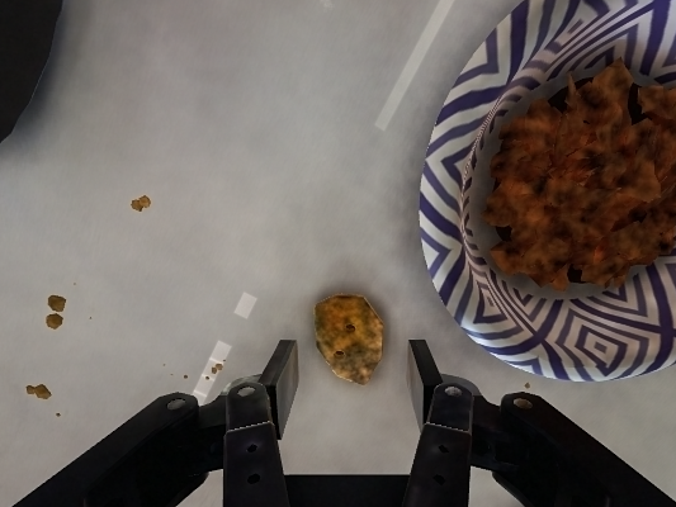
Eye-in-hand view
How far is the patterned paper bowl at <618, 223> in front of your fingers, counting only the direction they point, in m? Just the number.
0.006
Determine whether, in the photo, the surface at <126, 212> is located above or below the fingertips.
above
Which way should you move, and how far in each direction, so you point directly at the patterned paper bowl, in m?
right by 0.110, up by 0.058
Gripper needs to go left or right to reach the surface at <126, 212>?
left
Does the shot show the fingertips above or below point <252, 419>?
above
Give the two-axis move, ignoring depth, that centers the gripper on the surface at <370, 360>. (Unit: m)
right by 0.008, down by 0.010
